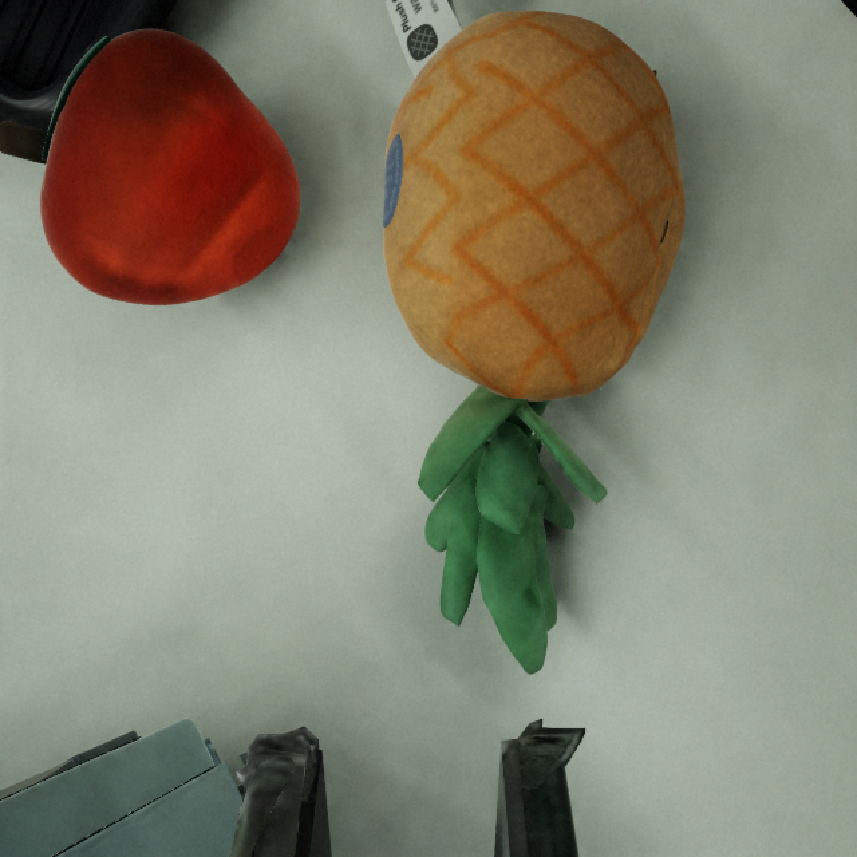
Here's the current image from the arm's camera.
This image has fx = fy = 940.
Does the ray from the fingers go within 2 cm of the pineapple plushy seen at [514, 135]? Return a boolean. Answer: False
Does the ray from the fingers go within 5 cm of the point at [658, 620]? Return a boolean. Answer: False
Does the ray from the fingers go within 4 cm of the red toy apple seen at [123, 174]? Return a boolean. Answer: False
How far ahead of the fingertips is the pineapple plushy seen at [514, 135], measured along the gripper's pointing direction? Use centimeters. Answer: 15.1 cm
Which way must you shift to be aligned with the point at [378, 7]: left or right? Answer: Left
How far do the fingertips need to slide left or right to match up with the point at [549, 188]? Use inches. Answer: Right by 1.2 in
